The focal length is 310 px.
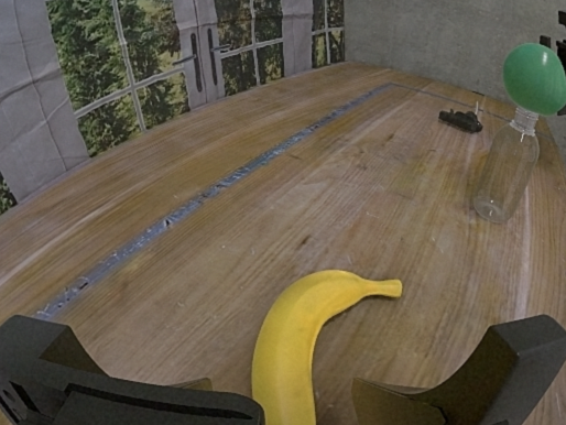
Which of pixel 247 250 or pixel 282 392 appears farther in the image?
pixel 247 250

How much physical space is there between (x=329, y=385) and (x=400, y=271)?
124 mm

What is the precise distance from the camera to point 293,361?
0.163m

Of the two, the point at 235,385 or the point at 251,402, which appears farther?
the point at 235,385

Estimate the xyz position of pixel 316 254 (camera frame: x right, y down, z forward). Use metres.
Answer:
(0.031, 0.039, 0.275)

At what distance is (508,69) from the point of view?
0.218 m

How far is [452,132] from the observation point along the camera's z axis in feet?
1.678

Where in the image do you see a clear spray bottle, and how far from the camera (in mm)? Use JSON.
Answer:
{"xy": [522, 156], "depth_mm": 244}

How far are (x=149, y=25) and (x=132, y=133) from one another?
0.666 feet

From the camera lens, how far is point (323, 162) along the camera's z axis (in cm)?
40.9

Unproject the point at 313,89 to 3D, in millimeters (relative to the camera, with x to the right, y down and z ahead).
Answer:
(72, -296, 695)

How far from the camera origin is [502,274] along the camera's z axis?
244 mm

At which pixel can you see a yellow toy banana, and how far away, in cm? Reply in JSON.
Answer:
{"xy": [291, 336], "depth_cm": 17.5}

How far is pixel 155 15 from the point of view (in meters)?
0.436

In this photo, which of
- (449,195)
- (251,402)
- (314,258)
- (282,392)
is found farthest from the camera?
(449,195)

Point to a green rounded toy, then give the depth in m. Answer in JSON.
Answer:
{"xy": [529, 84], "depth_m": 0.198}

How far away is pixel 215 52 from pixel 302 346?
2.010ft

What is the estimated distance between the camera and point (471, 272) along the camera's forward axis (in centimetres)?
25.0

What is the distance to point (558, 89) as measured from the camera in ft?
0.600

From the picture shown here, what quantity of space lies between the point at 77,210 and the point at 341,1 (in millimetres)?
1043
